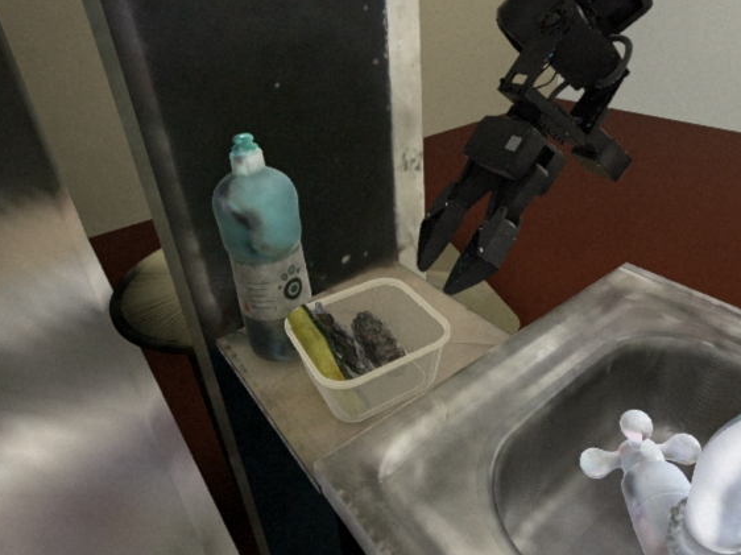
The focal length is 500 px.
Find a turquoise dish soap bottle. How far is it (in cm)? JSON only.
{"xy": [259, 257], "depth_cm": 50.5}
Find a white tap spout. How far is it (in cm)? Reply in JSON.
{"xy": [733, 493], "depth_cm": 15.3}
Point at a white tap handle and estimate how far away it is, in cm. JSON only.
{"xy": [637, 431], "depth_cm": 21.8}
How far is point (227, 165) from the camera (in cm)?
54.8
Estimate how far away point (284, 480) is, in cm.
79.2
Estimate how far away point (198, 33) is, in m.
0.483
